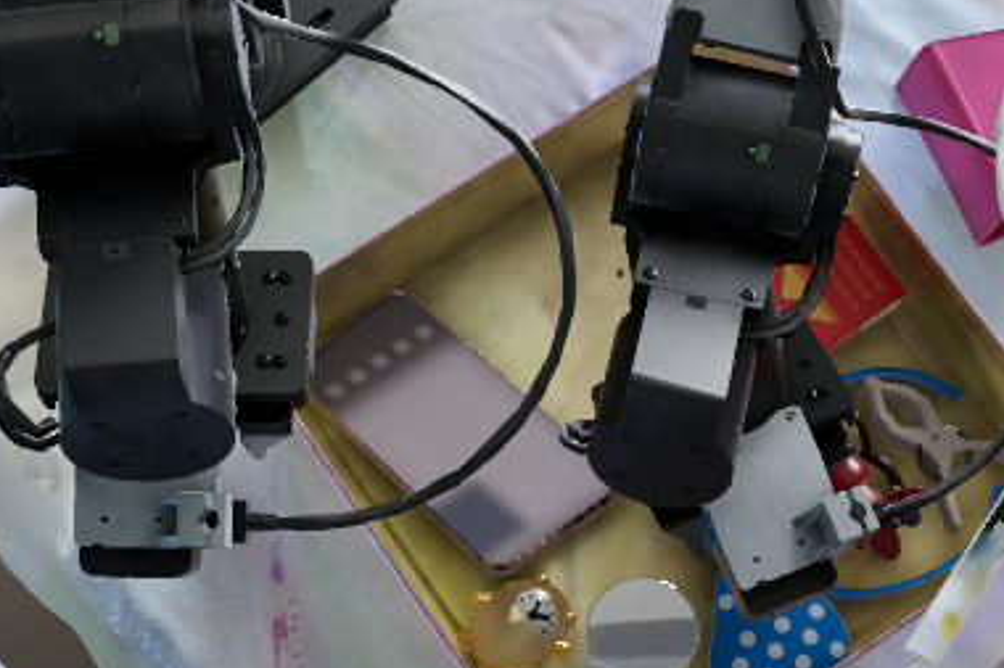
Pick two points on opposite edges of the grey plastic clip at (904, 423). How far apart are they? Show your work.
Actual size: about 6.1 cm
Opposite edges: (858, 390), (955, 459)
Size in pixels = sqrt((955 - 858)^2 + (459 - 390)^2) = 119 px
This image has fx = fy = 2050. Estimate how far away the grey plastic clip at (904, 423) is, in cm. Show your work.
Depth = focal length * actual size / size in pixels = 2050 * 6.1 / 119 = 105.1 cm
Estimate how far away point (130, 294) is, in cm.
64.5
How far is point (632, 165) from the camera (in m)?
0.761
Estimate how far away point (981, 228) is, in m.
1.020
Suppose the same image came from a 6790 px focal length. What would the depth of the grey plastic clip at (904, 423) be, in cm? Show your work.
Depth = focal length * actual size / size in pixels = 6790 * 6.1 / 119 = 348.1 cm
